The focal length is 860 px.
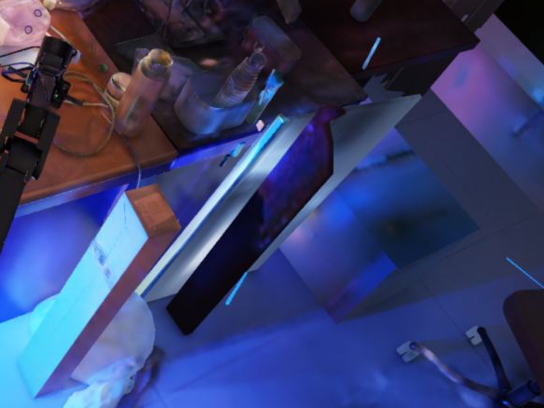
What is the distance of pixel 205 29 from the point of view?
7.284ft

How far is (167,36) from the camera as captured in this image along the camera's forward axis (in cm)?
213.1

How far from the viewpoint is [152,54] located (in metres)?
1.759

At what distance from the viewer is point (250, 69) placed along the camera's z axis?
1.926 metres

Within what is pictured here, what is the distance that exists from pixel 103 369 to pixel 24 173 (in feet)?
3.437

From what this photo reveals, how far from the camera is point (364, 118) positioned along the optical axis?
217.3 centimetres

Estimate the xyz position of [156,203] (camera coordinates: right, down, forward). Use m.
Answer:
(-0.238, -0.001, 1.750)

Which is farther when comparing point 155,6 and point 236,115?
point 155,6

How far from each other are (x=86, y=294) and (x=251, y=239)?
505 millimetres

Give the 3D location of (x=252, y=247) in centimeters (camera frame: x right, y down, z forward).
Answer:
(-5.2, 11.3, 224.2)

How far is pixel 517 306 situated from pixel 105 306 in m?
1.294

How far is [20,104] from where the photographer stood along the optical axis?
1346mm

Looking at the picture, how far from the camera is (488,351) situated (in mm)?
3031

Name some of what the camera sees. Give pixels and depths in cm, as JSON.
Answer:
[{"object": "dark rectangular panel", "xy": [243, 238], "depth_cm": 225.8}, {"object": "tall carton", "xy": [95, 283], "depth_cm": 187.0}, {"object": "brown thermos bottle", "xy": [150, 82], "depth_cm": 175.0}]

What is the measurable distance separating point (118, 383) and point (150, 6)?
3.320ft

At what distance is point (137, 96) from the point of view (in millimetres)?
1782
